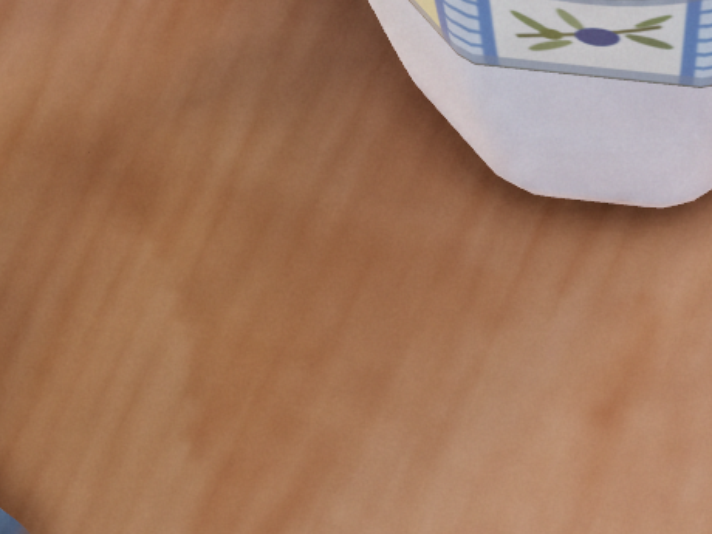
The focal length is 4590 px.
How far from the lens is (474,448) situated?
599 mm

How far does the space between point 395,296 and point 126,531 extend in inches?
1.92

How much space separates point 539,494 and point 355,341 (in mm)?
33

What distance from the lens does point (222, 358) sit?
0.607 meters

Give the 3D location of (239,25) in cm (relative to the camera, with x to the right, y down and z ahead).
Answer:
(-1.6, -3.3, 63.2)

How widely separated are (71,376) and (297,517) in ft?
0.121

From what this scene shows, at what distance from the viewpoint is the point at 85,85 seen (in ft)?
2.060

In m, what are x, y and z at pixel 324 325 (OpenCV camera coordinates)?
(-0.004, 0.008, 0.608)

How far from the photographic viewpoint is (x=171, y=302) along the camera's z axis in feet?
2.005

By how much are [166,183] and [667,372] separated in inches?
2.88

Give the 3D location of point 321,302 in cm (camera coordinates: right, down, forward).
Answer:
(-0.5, 0.5, 61.0)

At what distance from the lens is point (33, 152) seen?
0.623m

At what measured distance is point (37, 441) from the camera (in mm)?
602

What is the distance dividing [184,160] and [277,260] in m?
0.020

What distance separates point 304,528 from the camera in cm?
59.4

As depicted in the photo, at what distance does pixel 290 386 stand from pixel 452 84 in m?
0.048

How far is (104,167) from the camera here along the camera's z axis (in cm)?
62.2

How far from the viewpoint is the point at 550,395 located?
23.70 inches
